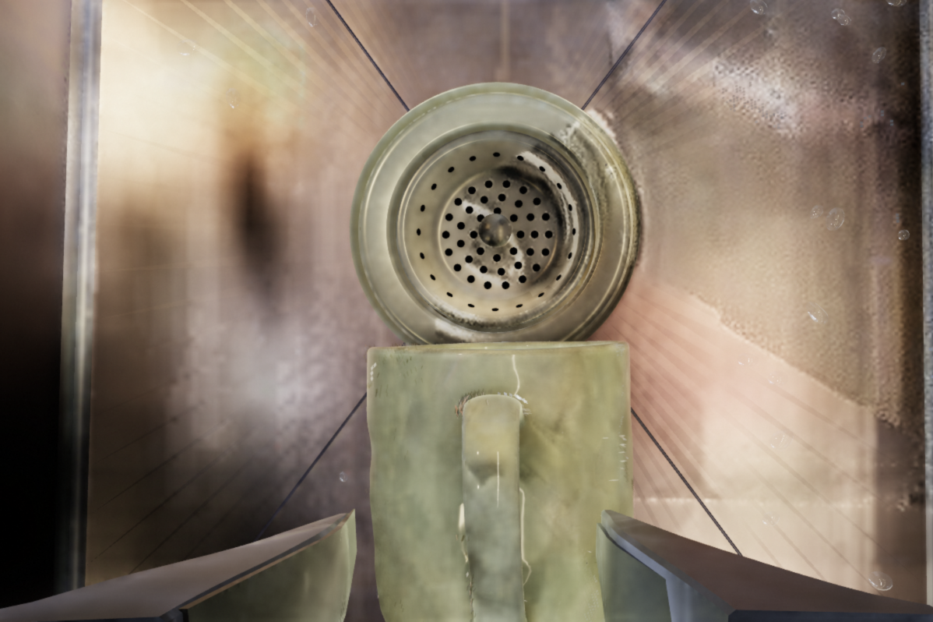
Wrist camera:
Query: how far left or right do the fingers have to go to be in line with the sink strainer
[inches] Just the number. Positive means right.
Result: 0.3
Query: Which way should you move, and how far in each direction, so you point directly at the spot at 471,4 (inches)? Just the number. Positive means right and up.
Result: [-0.2, 5.2]
Query: Per the end effector's camera, does it need to go up or down to point at the sink strainer?
Result: up
Query: In which lateral direction, left or right, does the spot at 914,57 sit relative to the gripper?
Result: right
